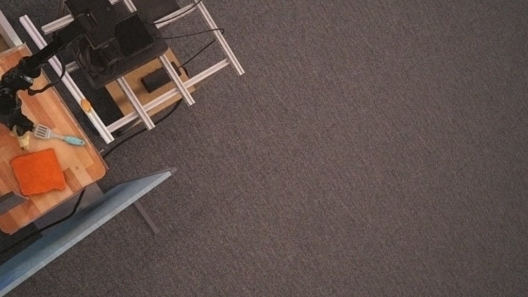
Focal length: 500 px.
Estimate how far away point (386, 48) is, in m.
2.520
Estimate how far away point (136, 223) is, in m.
1.857
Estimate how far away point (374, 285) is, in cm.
228.8
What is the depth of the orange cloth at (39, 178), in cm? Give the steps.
Actual size ≈ 10.7 cm
Opposite edges: (32, 152), (43, 193)
Size in pixels = √((43 − 32)² + (193 − 152)²) = 42 px
Distance = focal length × actual size ÷ size in pixels = 500 × 10.7 ÷ 42 = 127.4 cm
